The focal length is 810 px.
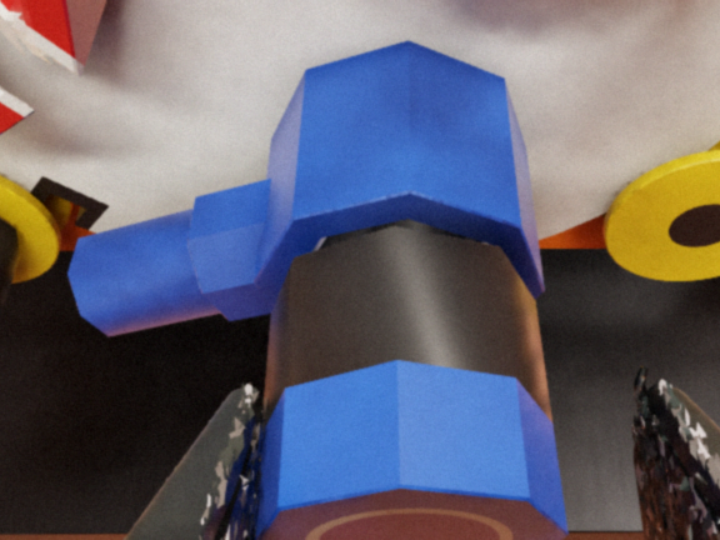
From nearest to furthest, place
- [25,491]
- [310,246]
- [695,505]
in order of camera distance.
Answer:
[695,505] → [310,246] → [25,491]

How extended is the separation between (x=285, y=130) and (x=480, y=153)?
0.03 meters

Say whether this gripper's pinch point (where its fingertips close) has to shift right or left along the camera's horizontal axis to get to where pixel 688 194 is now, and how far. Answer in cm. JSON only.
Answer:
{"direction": "right", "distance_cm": 4.2}

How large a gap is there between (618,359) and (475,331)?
0.12 meters

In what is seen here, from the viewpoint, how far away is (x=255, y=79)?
120mm

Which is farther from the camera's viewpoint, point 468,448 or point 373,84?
point 373,84

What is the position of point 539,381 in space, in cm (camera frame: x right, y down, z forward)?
(2.2, 1.4, 10.0)

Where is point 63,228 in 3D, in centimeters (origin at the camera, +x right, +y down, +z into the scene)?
(-5.8, -0.8, 16.0)

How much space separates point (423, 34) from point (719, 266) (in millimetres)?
76

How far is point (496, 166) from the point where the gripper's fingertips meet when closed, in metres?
0.03

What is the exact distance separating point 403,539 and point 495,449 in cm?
1.7

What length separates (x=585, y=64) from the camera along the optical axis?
0.12 m

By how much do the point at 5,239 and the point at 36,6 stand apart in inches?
2.74

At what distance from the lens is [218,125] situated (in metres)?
0.13

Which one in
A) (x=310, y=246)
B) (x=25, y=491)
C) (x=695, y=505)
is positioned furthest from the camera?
(x=25, y=491)

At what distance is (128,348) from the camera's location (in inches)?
8.14

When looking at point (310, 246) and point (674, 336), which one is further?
point (674, 336)

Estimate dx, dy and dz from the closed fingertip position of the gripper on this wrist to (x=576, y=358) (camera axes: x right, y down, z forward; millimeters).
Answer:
(41, 2, 93)

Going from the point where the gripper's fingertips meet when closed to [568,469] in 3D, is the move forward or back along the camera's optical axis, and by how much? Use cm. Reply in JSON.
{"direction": "forward", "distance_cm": 7.6}

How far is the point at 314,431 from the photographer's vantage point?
87 mm

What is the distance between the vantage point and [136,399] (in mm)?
198

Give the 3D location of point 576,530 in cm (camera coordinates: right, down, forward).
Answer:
(4.7, 5.6, 17.2)

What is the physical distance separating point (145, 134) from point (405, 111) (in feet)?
0.15

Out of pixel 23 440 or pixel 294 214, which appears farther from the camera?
pixel 23 440

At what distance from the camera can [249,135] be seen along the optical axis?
0.424 ft

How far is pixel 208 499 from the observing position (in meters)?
0.08

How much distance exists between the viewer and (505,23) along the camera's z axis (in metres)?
0.11
